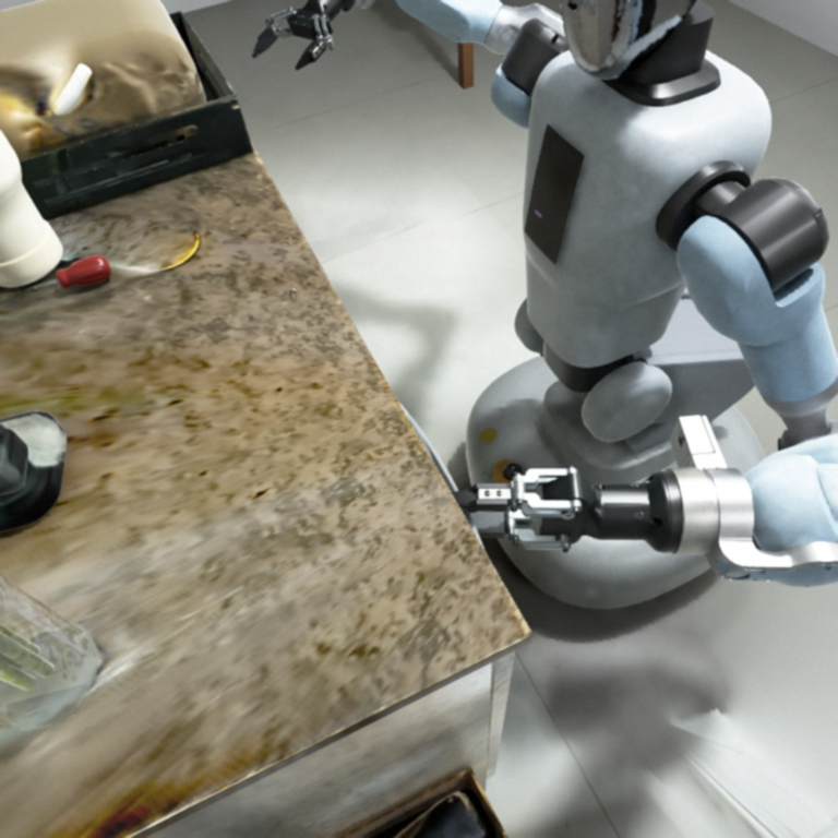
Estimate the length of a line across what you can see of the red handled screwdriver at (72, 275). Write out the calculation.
Real span ≈ 9.3 cm
Opposite edges: (21, 293), (108, 264)
Apparent span = √((108 − 21)² + (293 − 264)²) = 92 px
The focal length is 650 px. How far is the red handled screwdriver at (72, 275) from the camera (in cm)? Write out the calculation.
Depth = focal length × real span ÷ apparent span = 650 × 9.3 ÷ 92 = 65.7 cm
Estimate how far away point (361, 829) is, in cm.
70.2
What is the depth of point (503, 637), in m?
0.437
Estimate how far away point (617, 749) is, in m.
1.215
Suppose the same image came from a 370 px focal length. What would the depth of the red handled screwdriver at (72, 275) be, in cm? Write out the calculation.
Depth = focal length × real span ÷ apparent span = 370 × 9.3 ÷ 92 = 37.4 cm
